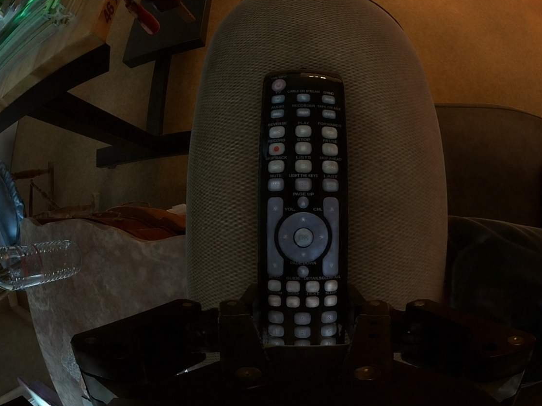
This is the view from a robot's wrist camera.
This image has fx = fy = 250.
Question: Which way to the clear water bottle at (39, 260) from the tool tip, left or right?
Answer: left

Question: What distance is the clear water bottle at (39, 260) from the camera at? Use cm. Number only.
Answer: 21.6

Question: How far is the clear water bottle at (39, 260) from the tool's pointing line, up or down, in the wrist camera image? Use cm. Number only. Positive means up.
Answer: -2.7

